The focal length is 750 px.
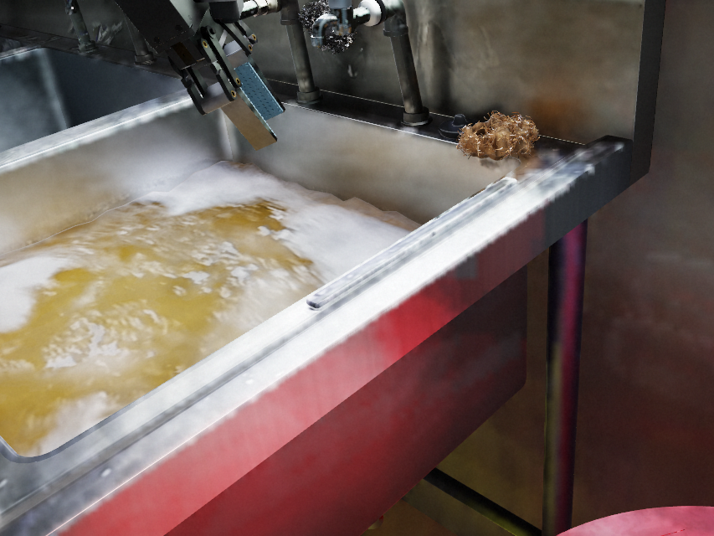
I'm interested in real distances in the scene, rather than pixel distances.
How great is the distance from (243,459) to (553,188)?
354mm

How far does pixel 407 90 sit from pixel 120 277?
1.250ft

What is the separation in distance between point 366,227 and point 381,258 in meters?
0.284

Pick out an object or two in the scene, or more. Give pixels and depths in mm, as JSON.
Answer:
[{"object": "brown scourer", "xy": [487, 141], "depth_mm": 739}]

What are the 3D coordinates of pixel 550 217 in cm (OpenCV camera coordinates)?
(16.6, -4.4, 64.6)

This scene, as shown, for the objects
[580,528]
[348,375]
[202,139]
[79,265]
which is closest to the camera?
[348,375]

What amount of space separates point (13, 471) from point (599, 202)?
535 mm

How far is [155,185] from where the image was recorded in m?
1.038

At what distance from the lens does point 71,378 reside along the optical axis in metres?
0.678

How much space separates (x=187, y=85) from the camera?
0.639m

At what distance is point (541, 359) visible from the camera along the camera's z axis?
999 millimetres

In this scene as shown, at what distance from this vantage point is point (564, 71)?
738 mm

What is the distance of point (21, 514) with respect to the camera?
1.287ft

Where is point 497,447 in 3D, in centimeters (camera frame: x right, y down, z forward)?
(21.5, 27.5, 115.0)

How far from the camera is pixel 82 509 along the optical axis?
38.6cm

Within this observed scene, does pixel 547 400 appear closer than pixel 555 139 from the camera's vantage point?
No

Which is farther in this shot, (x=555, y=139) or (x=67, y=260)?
(x=67, y=260)

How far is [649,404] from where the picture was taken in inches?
35.48
